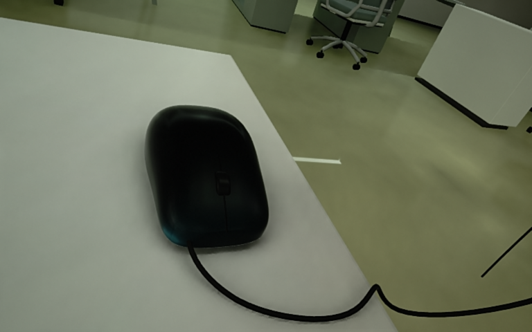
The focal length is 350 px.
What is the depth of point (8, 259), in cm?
13.9
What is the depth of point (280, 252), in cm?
18.2
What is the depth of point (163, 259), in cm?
15.9
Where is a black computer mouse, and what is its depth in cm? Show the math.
Position in the image: (223, 161)
Opposite edges: (150, 188), (259, 163)
Span in the image = √((259 − 150)² + (188 − 163)²) = 112 px
Real span ≈ 5.8 cm
Distance from the camera = focal length × real span ÷ span in the image = 350 × 5.8 ÷ 112 = 18.1 cm
